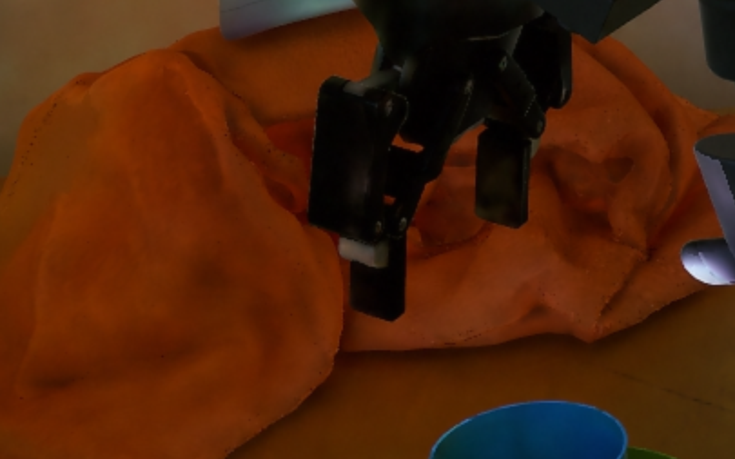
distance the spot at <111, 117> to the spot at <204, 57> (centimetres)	5
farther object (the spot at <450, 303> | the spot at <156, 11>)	spot at <156, 11>
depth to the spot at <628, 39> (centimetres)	200
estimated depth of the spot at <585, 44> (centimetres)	182
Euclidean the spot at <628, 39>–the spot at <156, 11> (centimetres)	25
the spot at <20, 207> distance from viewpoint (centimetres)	178
